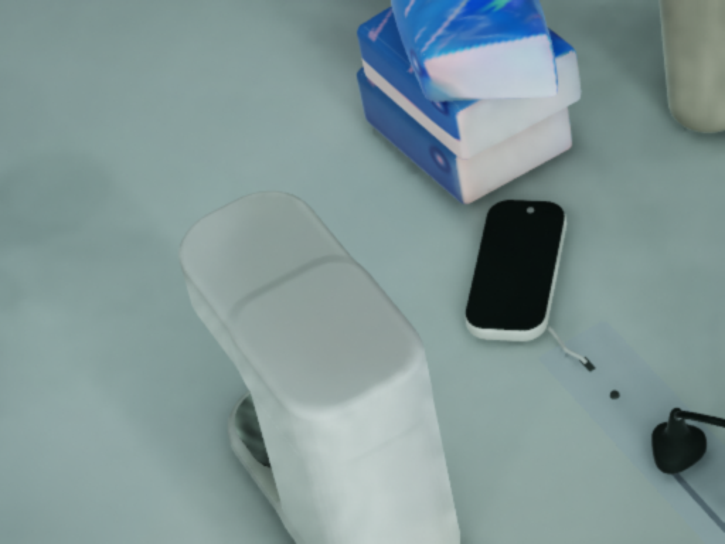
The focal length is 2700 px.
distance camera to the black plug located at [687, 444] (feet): 6.0
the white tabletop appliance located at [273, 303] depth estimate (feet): 5.6
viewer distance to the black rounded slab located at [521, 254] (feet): 6.4
